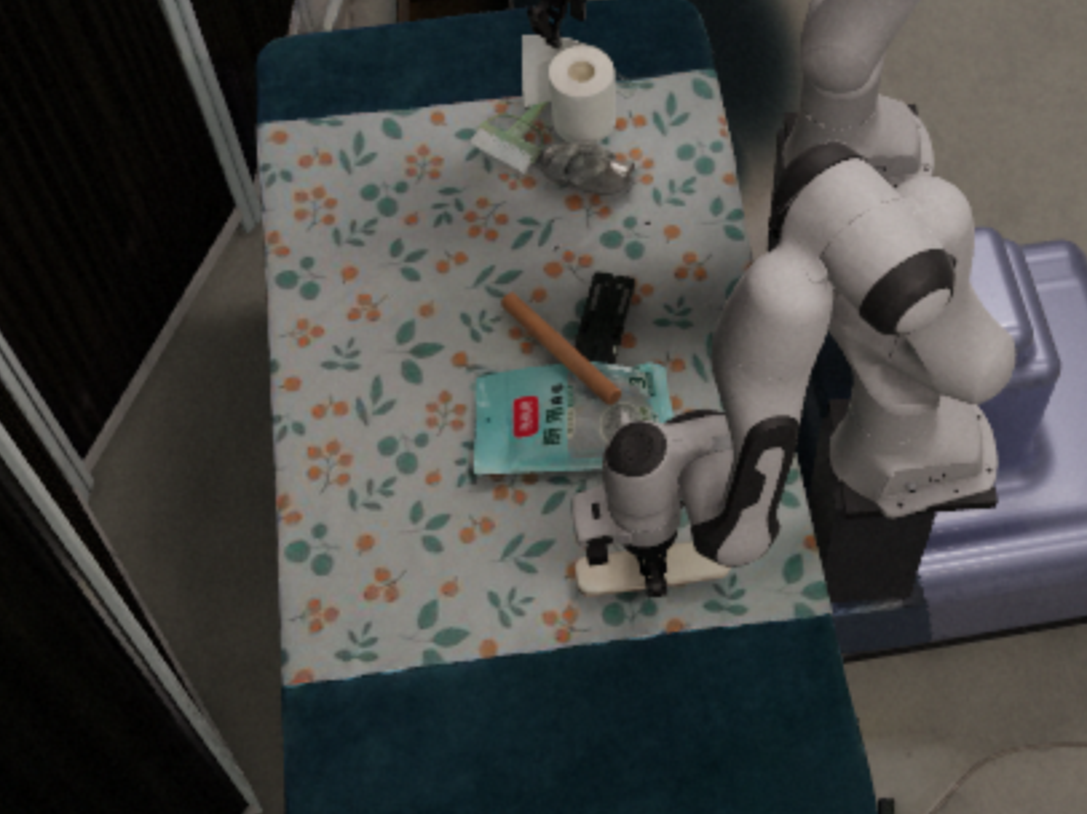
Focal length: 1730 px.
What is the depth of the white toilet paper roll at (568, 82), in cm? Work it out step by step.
Real span ≈ 14.3 cm
Endpoints: (568, 37), (568, 133)
Apparent span = 133 - 37 = 96 px
Distance from the camera = focal length * real span / apparent span = 1730 * 14.3 / 96 = 257.7 cm
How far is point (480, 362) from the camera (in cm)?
242.7
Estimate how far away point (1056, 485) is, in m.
2.716
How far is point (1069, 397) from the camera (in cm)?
280.0
